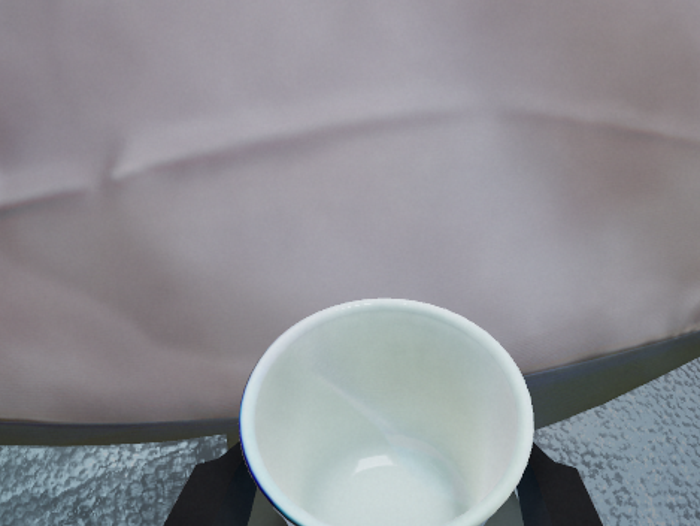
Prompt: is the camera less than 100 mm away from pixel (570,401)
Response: No.

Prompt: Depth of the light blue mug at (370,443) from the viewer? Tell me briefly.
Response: Roughly 203 mm.

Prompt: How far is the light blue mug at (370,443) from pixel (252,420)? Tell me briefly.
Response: Roughly 98 mm.

